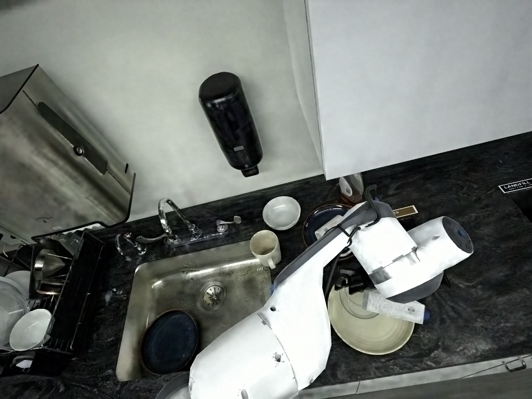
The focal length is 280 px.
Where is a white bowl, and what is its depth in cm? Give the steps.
Location: (279, 206)
Opposite edges: (268, 225), (295, 199)
Span in pixels = √((295 − 268)² + (225 − 199)²) = 37 px
Physical span ≈ 14.2 cm
Distance = focal length × physical span ÷ span in pixels = 280 × 14.2 ÷ 37 = 107.5 cm
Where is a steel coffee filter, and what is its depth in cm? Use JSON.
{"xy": [45, 264], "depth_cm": 92.4}
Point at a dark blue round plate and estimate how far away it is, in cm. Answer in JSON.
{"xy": [163, 353], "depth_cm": 99.1}
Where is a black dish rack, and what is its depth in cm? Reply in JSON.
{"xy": [78, 313], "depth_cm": 93.2}
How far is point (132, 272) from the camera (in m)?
1.076
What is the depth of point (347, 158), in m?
0.499
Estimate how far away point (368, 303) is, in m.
0.549
